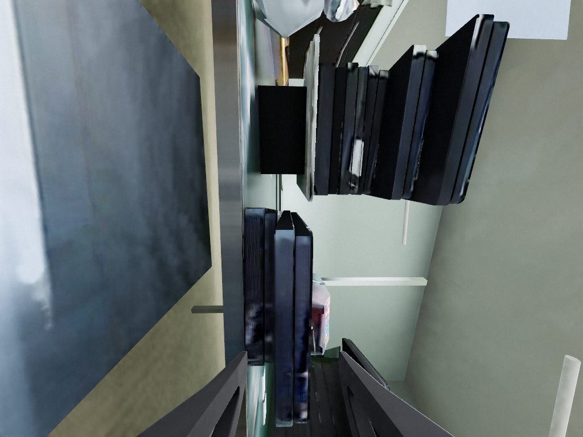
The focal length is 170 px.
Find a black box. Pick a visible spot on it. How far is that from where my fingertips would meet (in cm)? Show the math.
Where the fingertips would meet: at (293, 360), depth ≈ 9.8 cm
Black box: at (291, 116), depth ≈ 23.7 cm
Ahead = object depth - fingertip depth = 23.7 - 9.8 = 13.9 cm
Right of the fingertips ≈ -0.1 cm
Down from the fingertips ≈ -22.5 cm
Distance = √(ahead² + right² + down²) = √(13.9² + (-0.1)² + (-22.5)²) = 26.4 cm
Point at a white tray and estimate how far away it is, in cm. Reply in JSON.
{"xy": [310, 76], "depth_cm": 20.0}
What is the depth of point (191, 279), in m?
0.318
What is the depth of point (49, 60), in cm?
12.8
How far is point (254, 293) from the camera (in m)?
0.162
